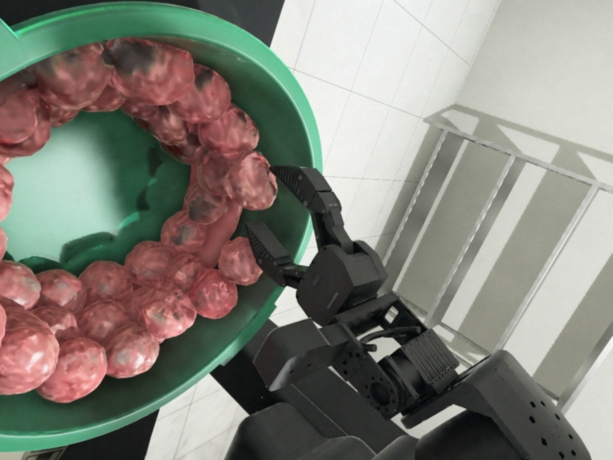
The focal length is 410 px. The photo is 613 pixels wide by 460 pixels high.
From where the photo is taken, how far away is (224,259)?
531 mm

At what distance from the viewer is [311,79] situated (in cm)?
185.6

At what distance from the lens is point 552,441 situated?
0.977 feet

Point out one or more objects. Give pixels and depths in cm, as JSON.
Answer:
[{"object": "meatball", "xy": [250, 177], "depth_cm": 48.1}]

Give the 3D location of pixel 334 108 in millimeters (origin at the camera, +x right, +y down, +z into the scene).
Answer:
(143, -609, 2085)

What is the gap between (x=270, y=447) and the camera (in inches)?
30.82

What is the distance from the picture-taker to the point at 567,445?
0.30 metres

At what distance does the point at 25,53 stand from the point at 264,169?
273mm

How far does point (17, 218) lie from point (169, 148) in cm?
18.0

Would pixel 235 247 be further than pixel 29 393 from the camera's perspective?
Yes

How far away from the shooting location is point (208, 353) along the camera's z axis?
0.55 m

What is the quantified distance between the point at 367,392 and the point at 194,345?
0.28 metres

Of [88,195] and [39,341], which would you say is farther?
[88,195]

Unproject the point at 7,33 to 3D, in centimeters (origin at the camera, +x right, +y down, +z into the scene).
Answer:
(-17.1, -11.2, 23.7)

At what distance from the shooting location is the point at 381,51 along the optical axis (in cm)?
215.9

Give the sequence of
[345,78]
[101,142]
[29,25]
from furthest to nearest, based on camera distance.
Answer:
[345,78], [101,142], [29,25]

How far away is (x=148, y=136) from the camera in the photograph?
0.51 meters

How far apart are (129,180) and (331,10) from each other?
60.67 inches
